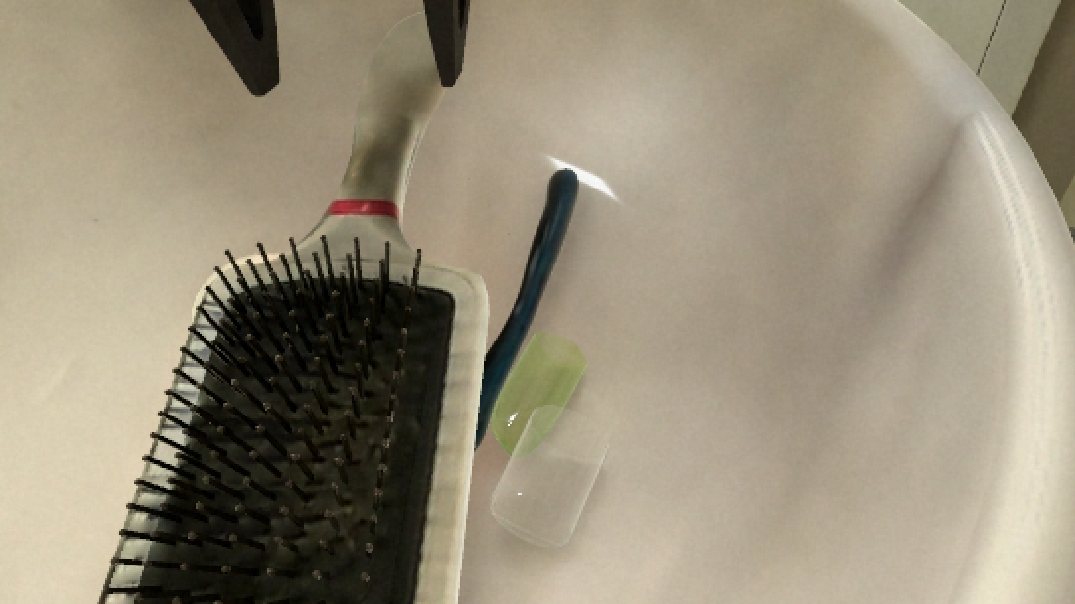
Prompt: Let me know whether the clear toothbrush cap at x=548, y=478 exceeds 0.01 meters in width. Reply YES or NO.
Response: YES

Prompt: What's the end-to-end length of the clear toothbrush cap at x=548, y=478, in metres? No need to be exact. Digits only.
Response: 0.04

